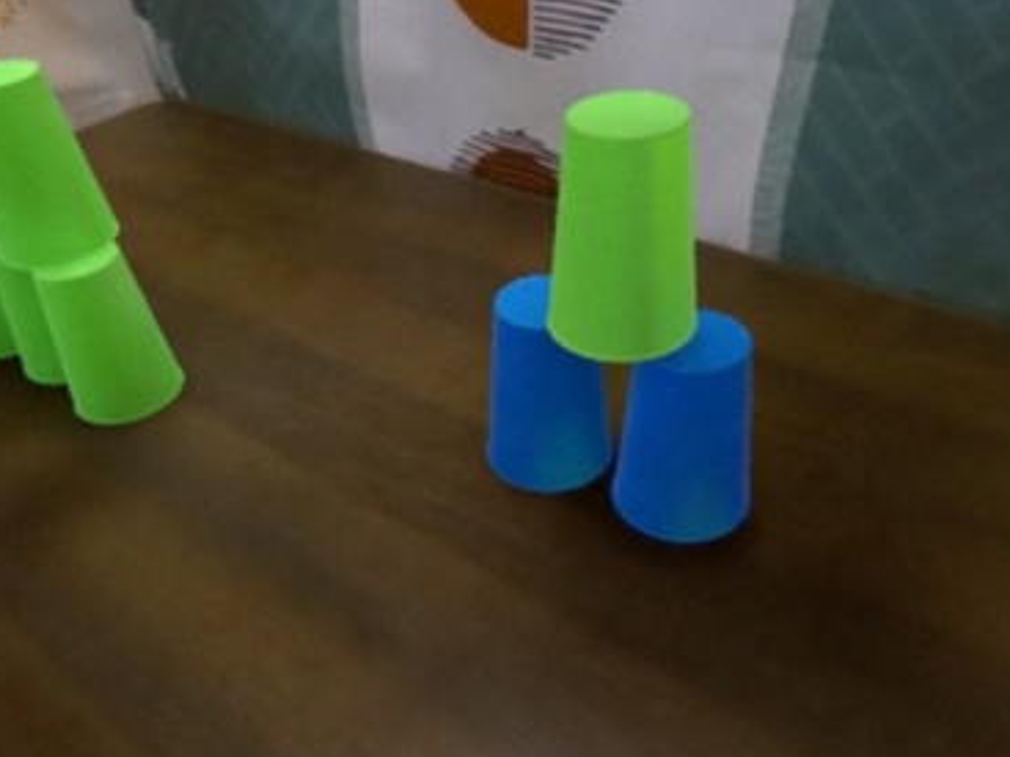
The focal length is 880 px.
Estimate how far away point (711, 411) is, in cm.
33.6
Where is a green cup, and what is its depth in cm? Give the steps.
Position in the image: (648, 166)
Edges: (621, 91), (621, 362)
Span in pixels = 362 − 91 = 271 px
Actual span ≈ 9.6 cm
Distance = focal length × actual span ÷ span in pixels = 880 × 9.6 ÷ 271 = 31.2 cm
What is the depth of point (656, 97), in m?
0.311
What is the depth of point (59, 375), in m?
0.501
